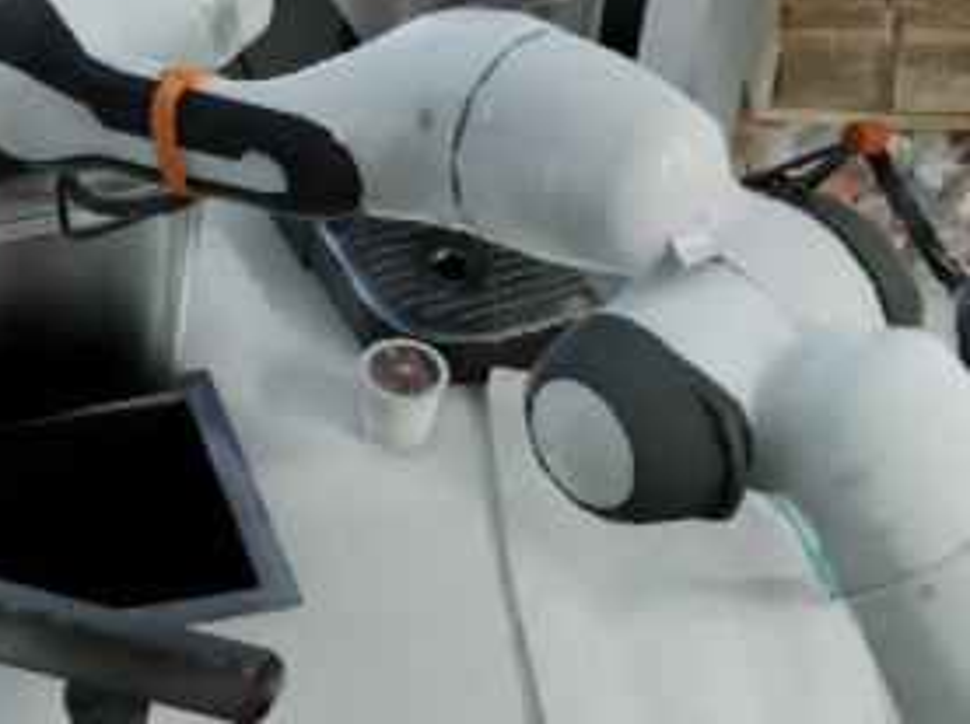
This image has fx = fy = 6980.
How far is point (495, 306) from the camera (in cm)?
392.2
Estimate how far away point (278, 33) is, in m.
3.95
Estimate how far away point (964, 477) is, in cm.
327.3
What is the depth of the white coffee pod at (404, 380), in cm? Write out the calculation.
Physical span ~ 6.0 cm
Edges: (404, 339), (404, 447)
Span in pixels = 447 - 339 = 108 px
Distance = focal length * physical span / span in pixels = 6980 * 6.0 / 108 = 387.8 cm
